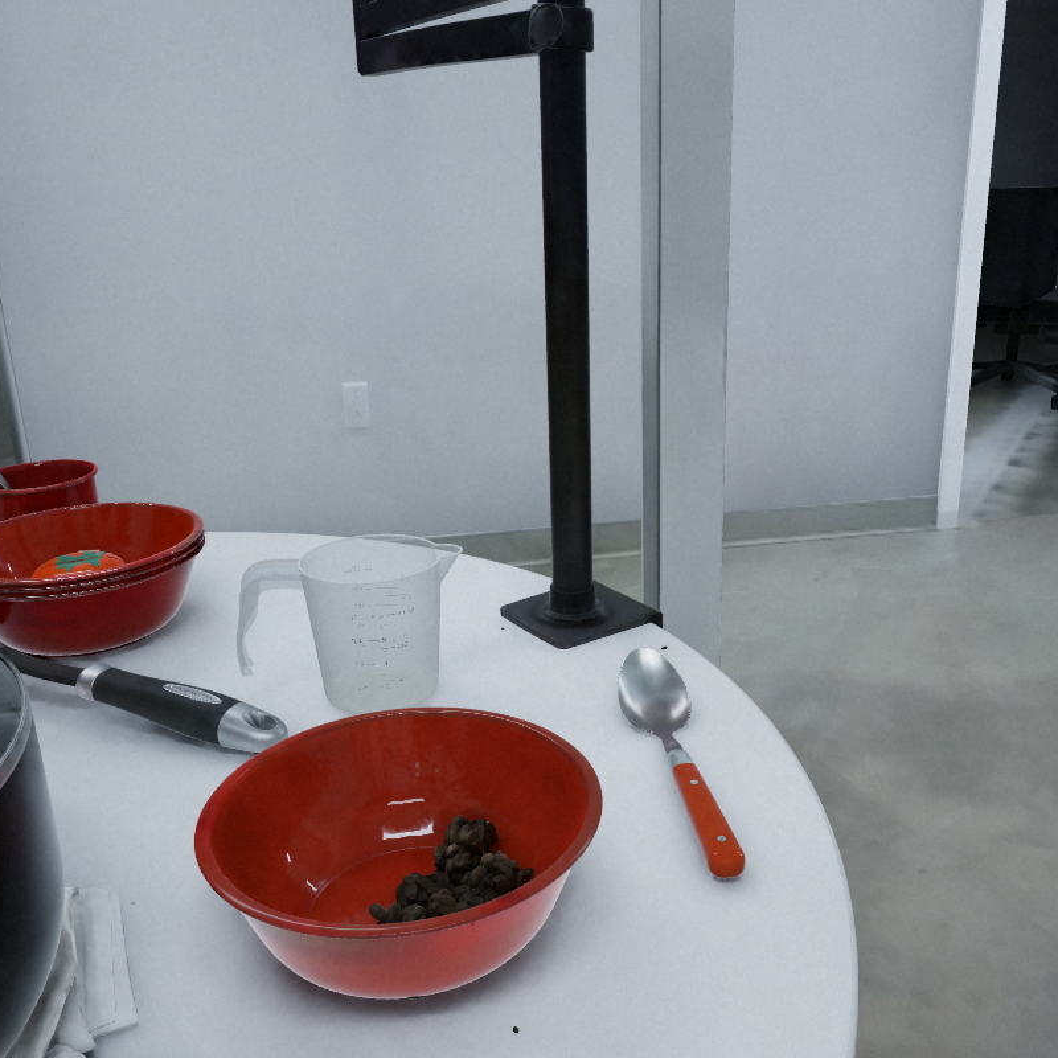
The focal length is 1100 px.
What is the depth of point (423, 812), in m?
0.52
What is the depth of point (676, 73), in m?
0.96
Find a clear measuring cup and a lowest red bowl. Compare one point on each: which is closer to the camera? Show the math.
Clear measuring cup: pixel (376, 634), depth: about 61.3 cm
Lowest red bowl: pixel (126, 612), depth: about 70.5 cm
Depths: 61.3 < 70.5
Answer: clear measuring cup
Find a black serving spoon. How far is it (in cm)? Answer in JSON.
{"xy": [208, 713], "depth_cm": 59.7}
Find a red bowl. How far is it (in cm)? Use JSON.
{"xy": [336, 840], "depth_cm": 49.8}
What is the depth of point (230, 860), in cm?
44.1
